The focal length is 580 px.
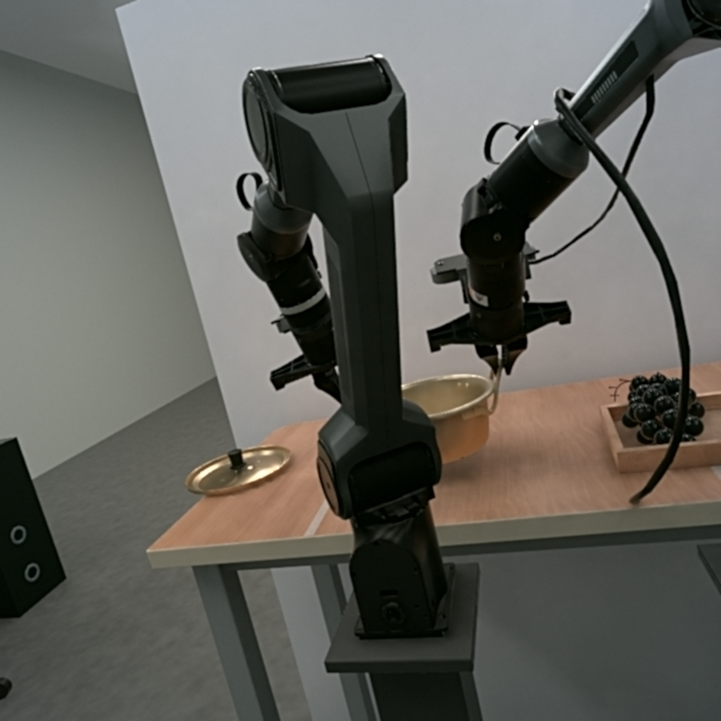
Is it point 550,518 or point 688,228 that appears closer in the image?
point 550,518

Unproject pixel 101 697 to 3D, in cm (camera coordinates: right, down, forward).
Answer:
(-71.2, 92.9, 158.8)

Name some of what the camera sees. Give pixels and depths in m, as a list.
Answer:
- gold lid [254, 469]: 0.887 m

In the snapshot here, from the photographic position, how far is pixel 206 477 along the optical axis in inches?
35.97

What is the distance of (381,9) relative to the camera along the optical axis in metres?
0.914

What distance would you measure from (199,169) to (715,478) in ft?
3.024

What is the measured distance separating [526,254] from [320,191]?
0.346 meters

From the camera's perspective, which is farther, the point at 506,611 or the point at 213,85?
the point at 506,611

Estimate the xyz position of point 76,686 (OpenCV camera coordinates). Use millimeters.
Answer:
(-817, 938, 1659)

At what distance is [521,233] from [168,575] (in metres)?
2.100

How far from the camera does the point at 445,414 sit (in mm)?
645

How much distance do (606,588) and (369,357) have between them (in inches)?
35.13

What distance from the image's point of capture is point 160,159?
105.5cm

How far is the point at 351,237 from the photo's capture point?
1.189 feet

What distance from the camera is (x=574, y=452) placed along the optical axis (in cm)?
71.3

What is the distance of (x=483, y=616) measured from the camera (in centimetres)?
113.0

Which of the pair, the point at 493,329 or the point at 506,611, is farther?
the point at 506,611

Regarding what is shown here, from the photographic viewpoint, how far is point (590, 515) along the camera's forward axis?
0.572 meters
